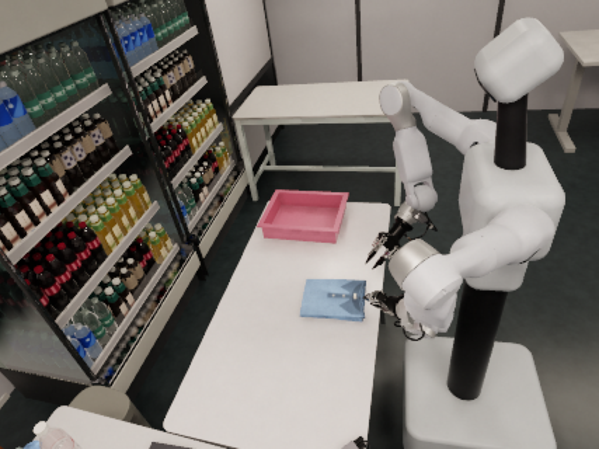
is the camera less than 5 m away from the table at (270,104)

yep

Find the distance between the spot at pixel (472,424) and the camera.

The camera is 1.59 m from the spot at pixel (472,424).

camera to the tub at (299,206) distance pls

Roughly 1.98 m.

Depth order question: does the spot at pixel (511,49) come after the shirt at (340,292) going away from the camera?

nope

Measure the table at (270,104) to the spot at pixel (211,359), straight line.

Straight line: 2.16 m.

Taking depth into account, what's the distance between the tub at (299,206) and the shirt at (340,292)?

Around 0.60 m.

Which is further off, the spot at pixel (564,226) or the spot at pixel (229,413)?

The spot at pixel (564,226) is the farther one.

